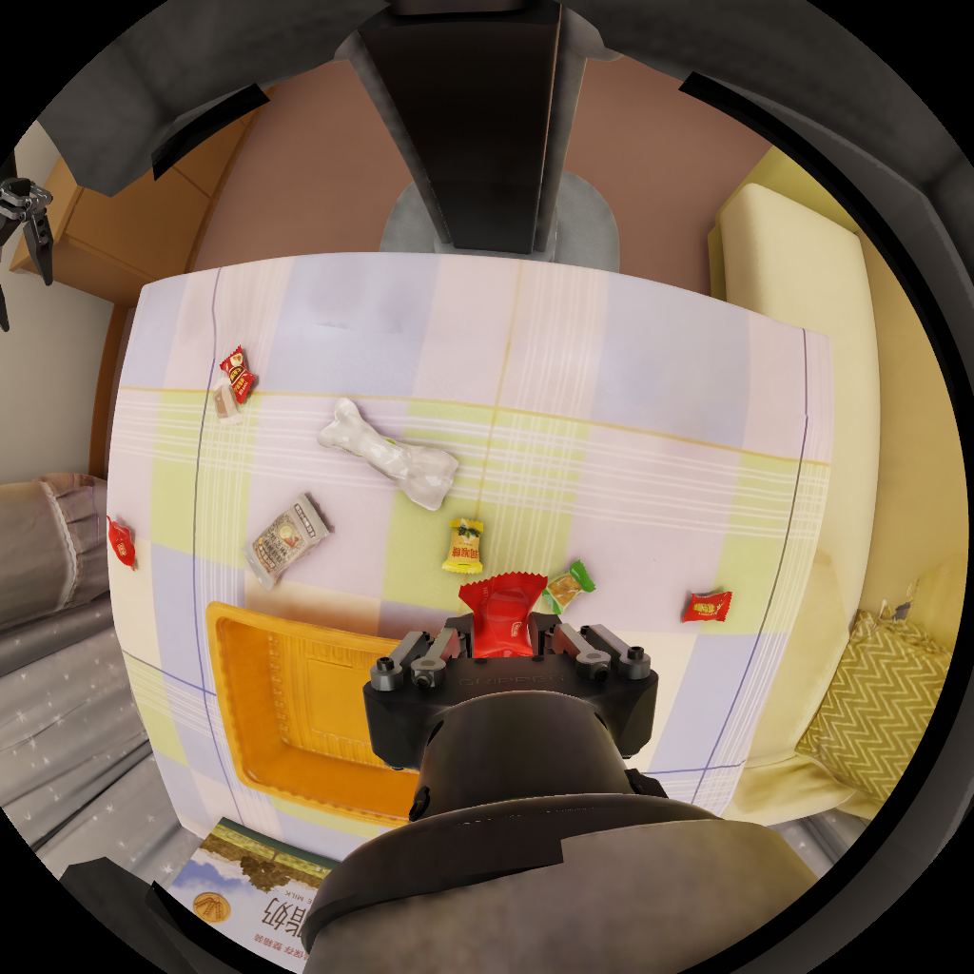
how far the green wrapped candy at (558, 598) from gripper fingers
87 millimeters
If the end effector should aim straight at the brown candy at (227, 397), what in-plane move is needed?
left by 240 millimeters, up by 156 millimeters
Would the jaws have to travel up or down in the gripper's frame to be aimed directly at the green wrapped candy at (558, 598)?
down
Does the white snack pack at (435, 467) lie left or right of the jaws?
left
